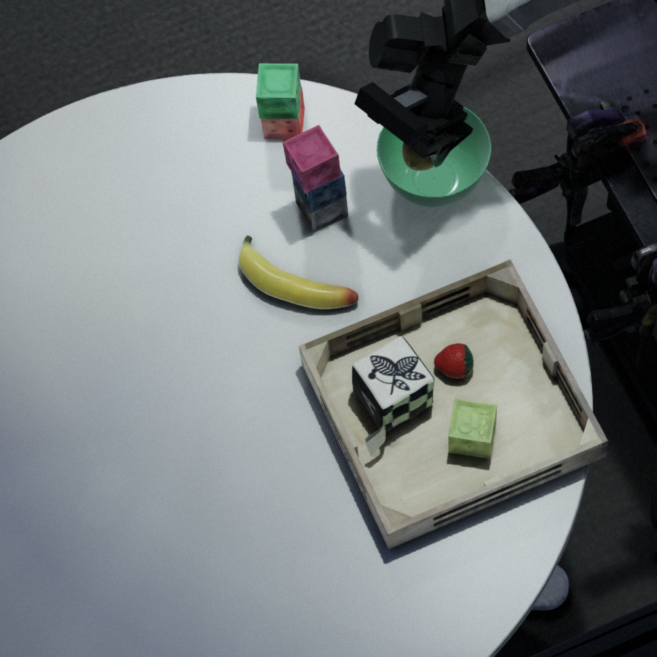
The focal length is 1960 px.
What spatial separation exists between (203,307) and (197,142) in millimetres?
255

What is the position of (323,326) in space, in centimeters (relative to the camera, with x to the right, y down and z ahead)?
(-0.6, -0.2, 257.6)

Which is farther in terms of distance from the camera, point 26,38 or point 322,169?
point 26,38

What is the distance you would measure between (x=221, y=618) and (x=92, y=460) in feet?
0.894

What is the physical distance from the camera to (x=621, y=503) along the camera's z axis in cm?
322.4

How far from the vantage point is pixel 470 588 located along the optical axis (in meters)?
2.406

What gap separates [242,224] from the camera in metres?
2.652

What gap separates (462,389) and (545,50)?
51.1 centimetres

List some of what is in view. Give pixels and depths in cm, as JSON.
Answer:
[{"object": "lime green block", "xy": [478, 421], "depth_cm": 244.3}, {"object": "gray block", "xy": [316, 221], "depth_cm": 262.2}, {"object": "red strawberry toy", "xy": [458, 357], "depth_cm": 249.5}, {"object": "magenta block", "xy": [301, 158], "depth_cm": 250.8}, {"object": "toy banana", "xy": [253, 269], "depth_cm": 258.1}]

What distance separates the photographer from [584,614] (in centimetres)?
314.7

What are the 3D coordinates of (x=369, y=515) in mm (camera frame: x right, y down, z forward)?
(51, 234, 2456)

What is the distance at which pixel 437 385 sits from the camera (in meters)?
2.522

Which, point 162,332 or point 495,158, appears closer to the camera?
point 162,332

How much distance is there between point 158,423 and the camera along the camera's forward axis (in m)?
2.531

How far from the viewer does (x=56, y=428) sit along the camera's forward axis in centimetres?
253.7

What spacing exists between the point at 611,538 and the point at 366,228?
84.4cm

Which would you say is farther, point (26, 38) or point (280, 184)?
point (26, 38)

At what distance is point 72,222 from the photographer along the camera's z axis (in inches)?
105.14
